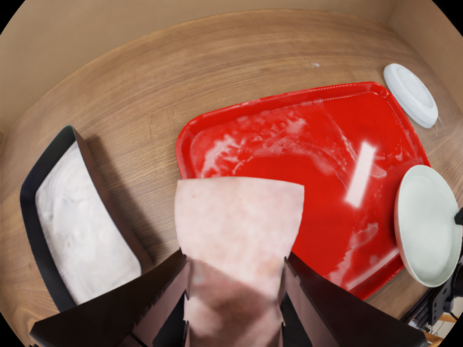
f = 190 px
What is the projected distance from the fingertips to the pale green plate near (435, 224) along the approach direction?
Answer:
The pale green plate near (435, 224) is 55 mm ahead.
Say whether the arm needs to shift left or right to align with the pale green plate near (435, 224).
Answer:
Right, judging by the image.
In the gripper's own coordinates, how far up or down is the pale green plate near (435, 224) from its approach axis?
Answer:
The TCP, moving up or down in the end effector's frame to center on the pale green plate near (435, 224), needs to go 58 mm down.
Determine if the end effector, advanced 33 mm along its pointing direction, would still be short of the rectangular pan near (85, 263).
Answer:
yes
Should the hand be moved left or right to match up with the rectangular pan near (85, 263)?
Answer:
The answer is left.
